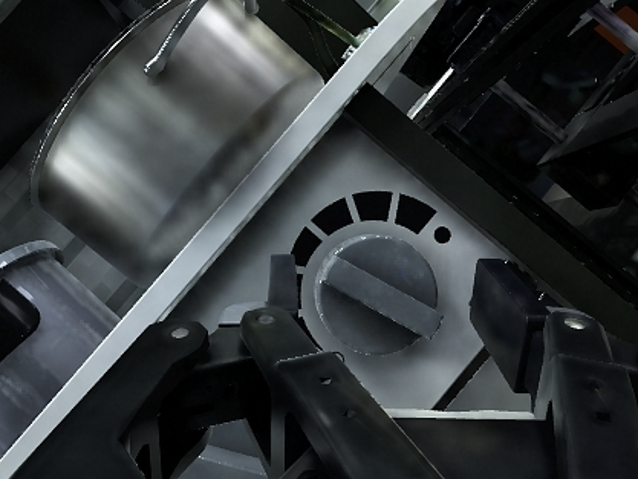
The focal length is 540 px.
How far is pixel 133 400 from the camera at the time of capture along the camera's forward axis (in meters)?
0.092

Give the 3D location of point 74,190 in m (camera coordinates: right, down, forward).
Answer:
(-0.082, -0.016, 0.176)

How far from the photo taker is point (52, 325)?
280 mm

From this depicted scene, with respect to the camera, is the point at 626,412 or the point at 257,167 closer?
the point at 626,412

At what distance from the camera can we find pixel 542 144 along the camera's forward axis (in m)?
0.788

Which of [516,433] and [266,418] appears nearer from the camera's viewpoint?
[516,433]

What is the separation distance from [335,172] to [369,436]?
0.123m

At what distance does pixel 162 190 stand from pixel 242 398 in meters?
0.077

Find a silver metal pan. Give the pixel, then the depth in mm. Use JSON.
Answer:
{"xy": [136, 162], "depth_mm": 166}

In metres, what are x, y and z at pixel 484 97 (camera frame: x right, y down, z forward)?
(0.167, -0.145, 0.558)

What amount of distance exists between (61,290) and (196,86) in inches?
7.35

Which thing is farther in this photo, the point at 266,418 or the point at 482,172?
the point at 482,172

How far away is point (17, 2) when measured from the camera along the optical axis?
12.68 inches

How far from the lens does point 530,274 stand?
19.5cm

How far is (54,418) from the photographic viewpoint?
0.556 ft

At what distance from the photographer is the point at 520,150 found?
78.4cm

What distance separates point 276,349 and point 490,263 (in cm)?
7.9

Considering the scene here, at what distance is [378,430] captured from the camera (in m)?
0.082
